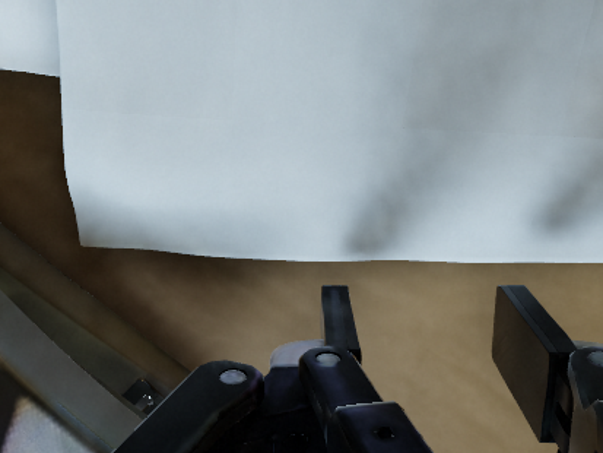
Can you tell how far pixel (342, 292) is from the camera? I need it in cm.

16.3cm.

Can you tell how far pixel (517, 300) is from the camera? I need it in cm.

15.6cm.

Can you tell how far pixel (495, 124) is from the camera? I need it in cm.

15.4cm.

Can you tell how far pixel (156, 72) is from the camera? I need it in cm.

13.9cm.

Can you tell how far pixel (301, 328) is from the camera? I need it in cm.

19.3cm.

Can you tell how far pixel (82, 408) is from the camera? I need it in cm.

15.5cm.

